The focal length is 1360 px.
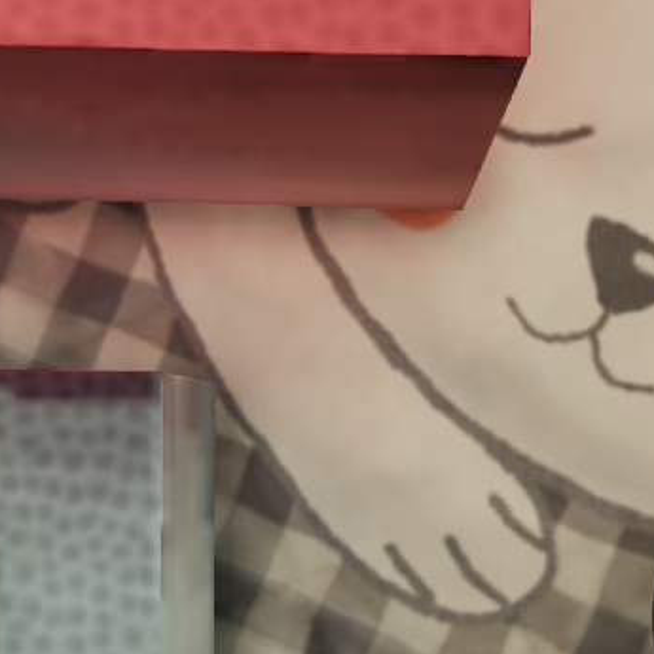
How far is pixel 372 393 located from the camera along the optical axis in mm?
235

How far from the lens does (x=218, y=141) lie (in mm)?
181

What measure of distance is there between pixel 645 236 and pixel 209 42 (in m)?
0.12

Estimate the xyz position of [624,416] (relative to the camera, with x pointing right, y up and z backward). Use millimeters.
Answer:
(50, -15, -232)

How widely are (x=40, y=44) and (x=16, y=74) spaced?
13 millimetres

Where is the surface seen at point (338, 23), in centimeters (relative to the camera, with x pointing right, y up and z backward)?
(0.1, 3.0, -13.5)

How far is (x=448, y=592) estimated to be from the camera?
0.23 metres

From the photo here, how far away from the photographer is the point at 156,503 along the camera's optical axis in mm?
173

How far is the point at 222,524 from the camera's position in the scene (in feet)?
0.77

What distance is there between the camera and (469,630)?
231mm

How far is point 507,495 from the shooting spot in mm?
233

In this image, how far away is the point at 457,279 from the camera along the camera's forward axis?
234 mm

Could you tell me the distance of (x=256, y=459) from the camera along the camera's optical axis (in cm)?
23.5

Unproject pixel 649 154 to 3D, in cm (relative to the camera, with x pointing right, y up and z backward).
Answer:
(5.5, 2.9, -23.5)

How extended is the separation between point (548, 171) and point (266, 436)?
0.218 ft

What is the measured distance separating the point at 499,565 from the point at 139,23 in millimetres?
128

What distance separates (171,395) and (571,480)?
0.268ft

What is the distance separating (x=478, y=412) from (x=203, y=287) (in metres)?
0.05
